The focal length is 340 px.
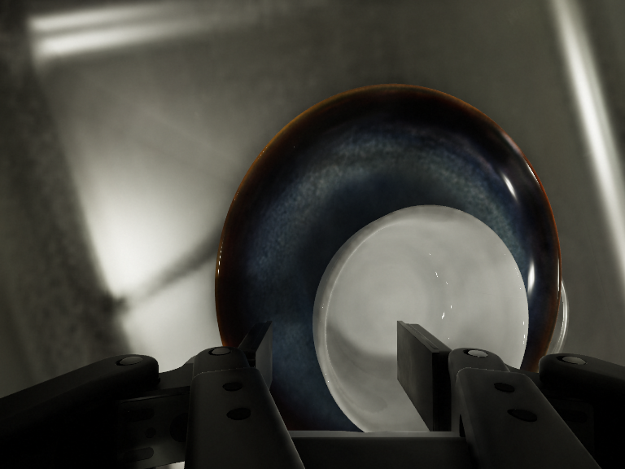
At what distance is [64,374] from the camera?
0.07 meters

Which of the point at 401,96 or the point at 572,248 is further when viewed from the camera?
the point at 572,248

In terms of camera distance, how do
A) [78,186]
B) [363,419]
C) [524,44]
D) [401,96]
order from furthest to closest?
[524,44], [401,96], [78,186], [363,419]

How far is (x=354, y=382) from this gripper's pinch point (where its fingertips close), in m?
0.08

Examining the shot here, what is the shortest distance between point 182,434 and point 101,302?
0.443 ft

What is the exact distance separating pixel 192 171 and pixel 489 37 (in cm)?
23.0

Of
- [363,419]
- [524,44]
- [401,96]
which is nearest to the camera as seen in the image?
[363,419]

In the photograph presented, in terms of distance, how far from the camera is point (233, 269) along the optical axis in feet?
0.57

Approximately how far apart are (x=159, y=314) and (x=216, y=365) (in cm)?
13.1

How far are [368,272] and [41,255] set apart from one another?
171mm

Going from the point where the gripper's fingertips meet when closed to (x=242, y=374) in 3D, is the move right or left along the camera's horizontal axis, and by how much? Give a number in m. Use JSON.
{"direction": "left", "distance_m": 0.020}

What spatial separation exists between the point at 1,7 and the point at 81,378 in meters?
0.20

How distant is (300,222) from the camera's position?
19.9 cm

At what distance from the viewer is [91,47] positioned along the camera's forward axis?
17.9cm

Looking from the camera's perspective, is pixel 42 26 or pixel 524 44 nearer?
pixel 42 26

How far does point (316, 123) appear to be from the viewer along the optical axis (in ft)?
0.61

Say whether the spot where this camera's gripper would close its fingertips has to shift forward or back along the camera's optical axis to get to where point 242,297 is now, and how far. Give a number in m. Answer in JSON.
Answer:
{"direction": "forward", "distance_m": 0.052}

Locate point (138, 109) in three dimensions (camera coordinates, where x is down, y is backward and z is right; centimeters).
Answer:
(-6.9, -18.6, -9.6)

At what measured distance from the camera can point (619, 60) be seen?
23.6 cm

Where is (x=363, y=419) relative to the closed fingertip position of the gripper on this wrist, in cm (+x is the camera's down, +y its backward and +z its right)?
(4.2, -2.8, 1.5)

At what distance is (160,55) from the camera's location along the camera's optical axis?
188mm

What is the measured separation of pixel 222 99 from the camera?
197mm

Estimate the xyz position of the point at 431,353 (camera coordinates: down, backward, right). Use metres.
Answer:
(0.031, -0.089, 0.031)

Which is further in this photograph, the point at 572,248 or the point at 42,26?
the point at 572,248

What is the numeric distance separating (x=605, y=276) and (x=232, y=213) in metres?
0.29

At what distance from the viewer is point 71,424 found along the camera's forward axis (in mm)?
65

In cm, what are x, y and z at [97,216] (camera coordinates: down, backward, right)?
(-0.9, -17.9, -11.4)
